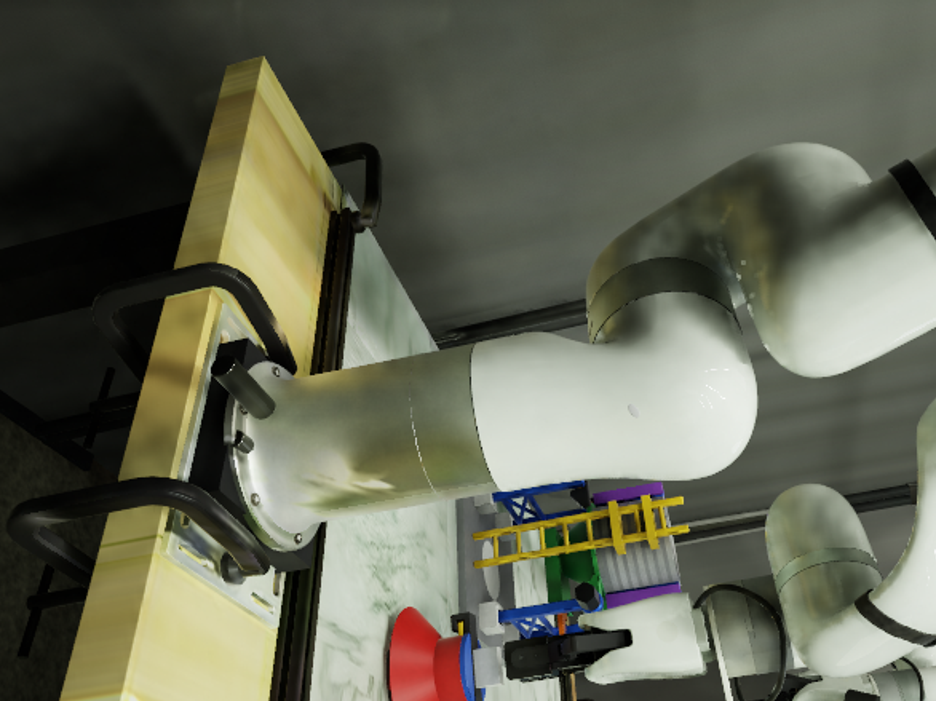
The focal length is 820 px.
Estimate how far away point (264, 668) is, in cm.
52.0
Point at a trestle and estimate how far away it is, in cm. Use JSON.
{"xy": [529, 612], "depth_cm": 95.7}
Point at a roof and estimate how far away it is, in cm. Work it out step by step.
Position in the image: (420, 676)
Endpoints: (386, 682), (459, 677)
Apparent size = sqrt((459 - 386)**2 + (682 - 677)**2) = 73 px
Real size ~ 6.3 cm
Depth = focal length * real size / apparent size = 820 * 6.3 / 73 = 70.8 cm
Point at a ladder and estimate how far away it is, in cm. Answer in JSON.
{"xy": [553, 551], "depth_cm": 96.3}
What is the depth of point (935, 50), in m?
0.912
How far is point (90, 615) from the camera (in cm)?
42.5
